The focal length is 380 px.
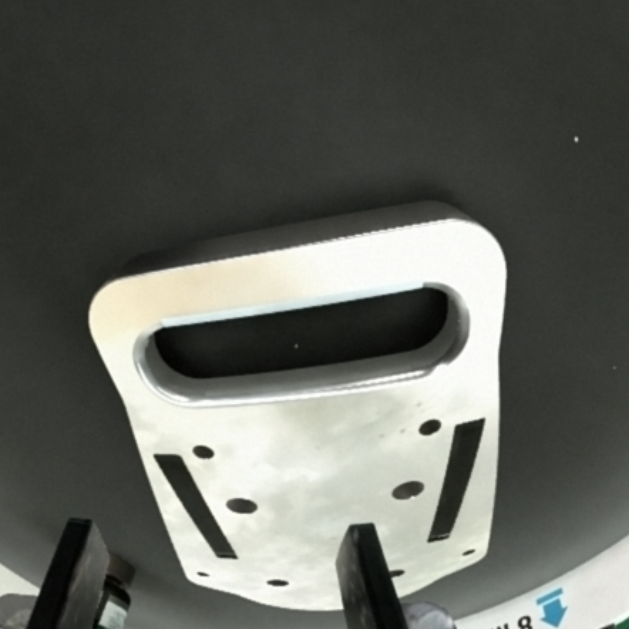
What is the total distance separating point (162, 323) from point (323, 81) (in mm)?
81

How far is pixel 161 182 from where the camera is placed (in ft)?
0.330

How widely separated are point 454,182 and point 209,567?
22.9cm

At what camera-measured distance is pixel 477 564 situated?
0.817 feet

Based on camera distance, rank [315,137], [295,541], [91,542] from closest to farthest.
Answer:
[91,542] → [315,137] → [295,541]

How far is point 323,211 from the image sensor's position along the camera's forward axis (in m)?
0.108

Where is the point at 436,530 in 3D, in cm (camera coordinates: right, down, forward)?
(6.6, 10.8, 16.8)

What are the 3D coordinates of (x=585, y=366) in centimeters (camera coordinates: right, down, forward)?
(12.7, 2.7, 14.7)

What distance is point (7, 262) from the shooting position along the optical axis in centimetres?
11.0

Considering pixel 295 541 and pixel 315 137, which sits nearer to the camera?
pixel 315 137

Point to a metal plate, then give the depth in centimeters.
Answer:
(349, 443), 12.9 centimeters

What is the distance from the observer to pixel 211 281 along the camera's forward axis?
9.6 centimetres

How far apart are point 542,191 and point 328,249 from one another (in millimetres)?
79

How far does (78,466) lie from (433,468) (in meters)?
0.178

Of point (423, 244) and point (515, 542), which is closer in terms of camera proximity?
point (423, 244)

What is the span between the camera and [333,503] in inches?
5.84

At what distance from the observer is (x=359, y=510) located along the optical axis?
15.2 cm

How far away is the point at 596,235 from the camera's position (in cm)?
11.6
